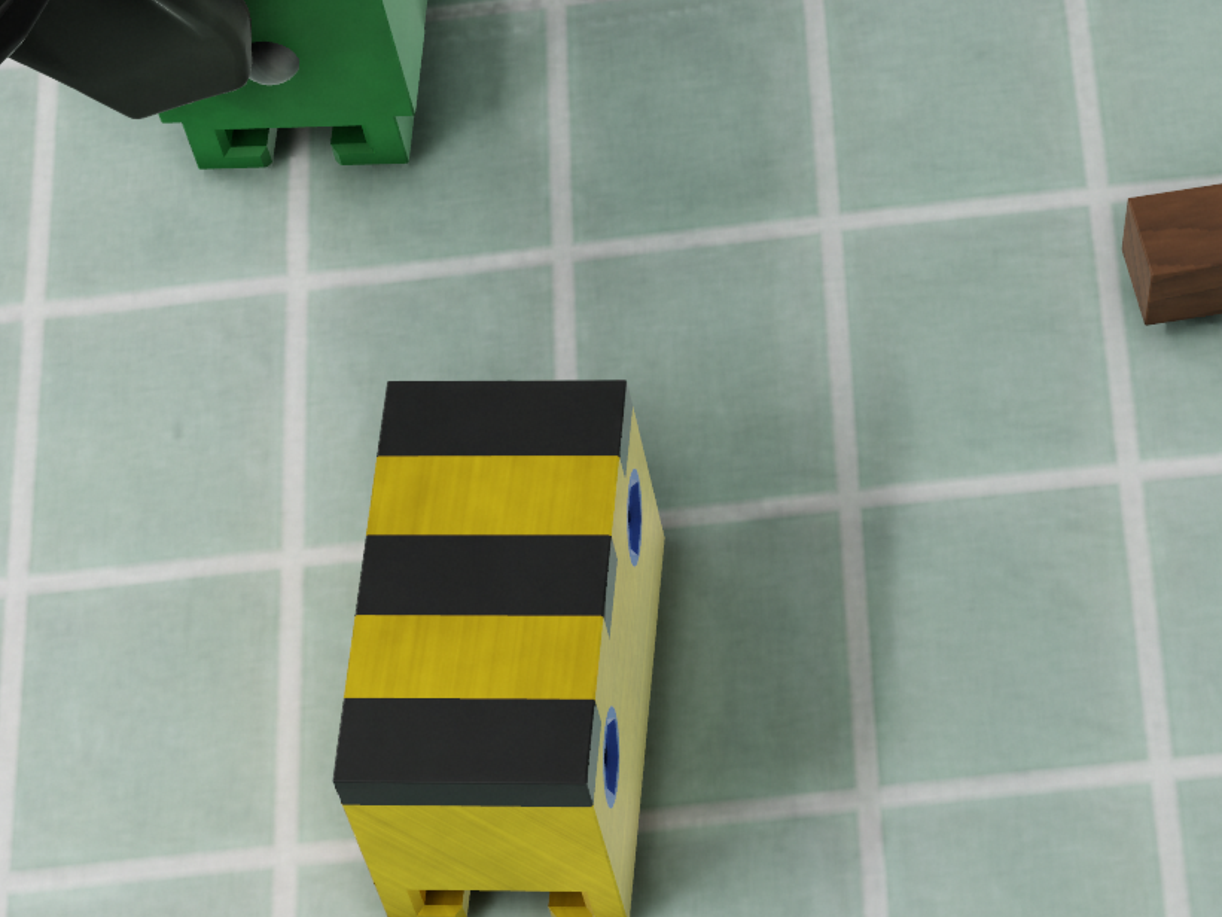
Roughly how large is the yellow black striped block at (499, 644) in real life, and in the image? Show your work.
Actual size ≈ 6.7 cm
Edges: (477, 890), (524, 379)
Size in the image = √((524 − 477)² + (890 − 379)²) = 513 px
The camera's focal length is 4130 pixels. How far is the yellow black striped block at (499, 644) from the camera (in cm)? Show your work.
Depth = focal length × actual size ÷ size in the image = 4130 × 6.7 ÷ 513 = 53.9 cm
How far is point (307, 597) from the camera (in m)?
0.574
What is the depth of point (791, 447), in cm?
57.7
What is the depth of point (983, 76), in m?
0.608
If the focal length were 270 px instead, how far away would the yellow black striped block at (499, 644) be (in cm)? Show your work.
Depth = focal length × actual size ÷ size in the image = 270 × 6.7 ÷ 513 = 3.5 cm
